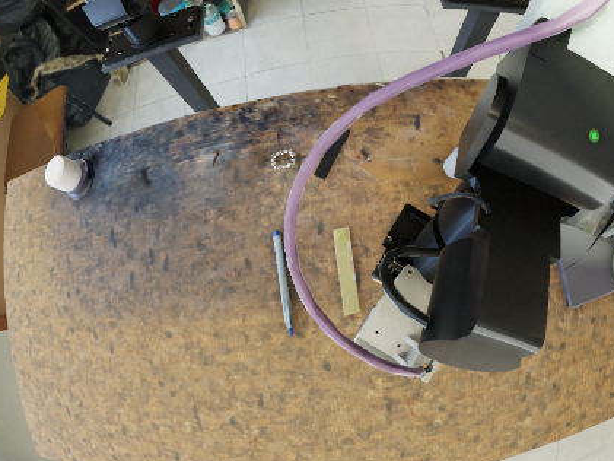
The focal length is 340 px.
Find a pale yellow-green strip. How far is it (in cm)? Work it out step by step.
Pixel: (346, 288)
Edges: (340, 227), (352, 313)
Span in the image = √((352 - 340)² + (313 - 227)²) = 87 px
True span ≈ 10.4 cm
Distance from the camera = focal length · true span / span in the image = 340 · 10.4 / 87 = 40.6 cm
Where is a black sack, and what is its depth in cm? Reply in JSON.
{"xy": [40, 38], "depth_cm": 86.8}
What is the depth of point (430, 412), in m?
0.391
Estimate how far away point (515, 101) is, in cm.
12.0
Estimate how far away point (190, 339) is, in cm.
40.0
